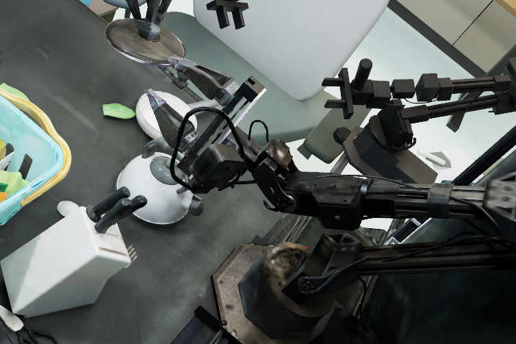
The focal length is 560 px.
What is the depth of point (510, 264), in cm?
63.9
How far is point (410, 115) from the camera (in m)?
1.16
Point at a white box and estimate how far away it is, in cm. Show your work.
Pixel: (55, 266)
Opposite edges: (11, 306), (120, 232)
Apparent size = sqrt((120 - 11)**2 + (306 - 232)**2) = 132 px
True size ~ 15.6 cm
Depth = focal length * true size / apparent size = 560 * 15.6 / 132 = 66.2 cm
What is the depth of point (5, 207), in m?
0.63
